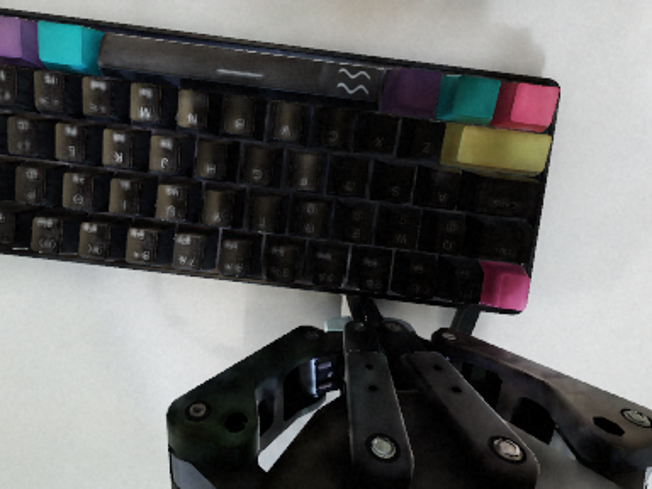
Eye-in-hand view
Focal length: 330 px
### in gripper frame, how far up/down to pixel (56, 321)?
down 1.3 centimetres

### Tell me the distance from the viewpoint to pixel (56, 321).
approx. 18.1 centimetres

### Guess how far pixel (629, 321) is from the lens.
approx. 18.1 centimetres

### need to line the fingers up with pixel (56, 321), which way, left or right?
left

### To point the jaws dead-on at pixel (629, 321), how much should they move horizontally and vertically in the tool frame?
right 15.1 centimetres, then down 1.3 centimetres

